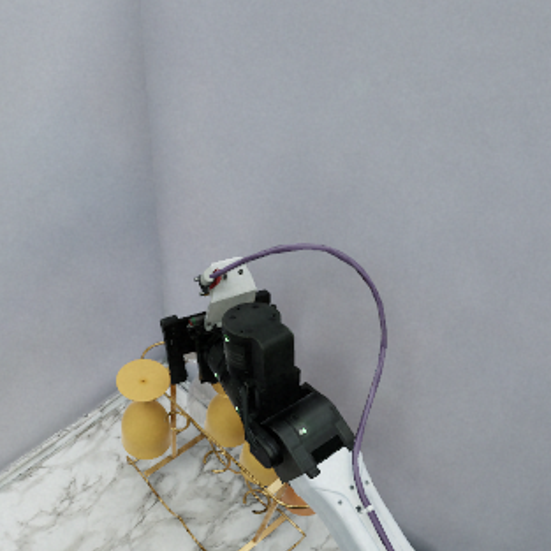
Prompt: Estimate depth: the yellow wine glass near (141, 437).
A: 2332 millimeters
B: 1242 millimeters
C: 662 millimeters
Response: C

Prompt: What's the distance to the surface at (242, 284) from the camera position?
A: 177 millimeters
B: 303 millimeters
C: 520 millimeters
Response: C

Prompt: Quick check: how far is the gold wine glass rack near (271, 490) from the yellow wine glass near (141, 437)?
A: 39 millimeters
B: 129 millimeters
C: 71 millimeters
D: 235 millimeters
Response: D

